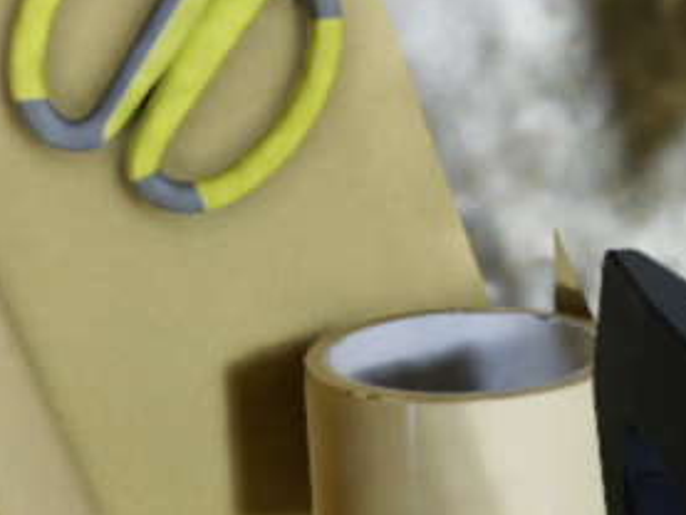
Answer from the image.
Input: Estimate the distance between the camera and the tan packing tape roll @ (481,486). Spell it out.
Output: Three hundred fifty-five millimetres.
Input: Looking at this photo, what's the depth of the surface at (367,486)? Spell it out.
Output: Three hundred sixty-six millimetres.
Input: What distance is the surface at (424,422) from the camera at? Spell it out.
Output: Three hundred fifty-three millimetres.
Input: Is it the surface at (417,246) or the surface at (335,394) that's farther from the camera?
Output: The surface at (417,246).
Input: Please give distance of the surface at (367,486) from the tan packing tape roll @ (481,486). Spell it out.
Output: Thirty-one millimetres.
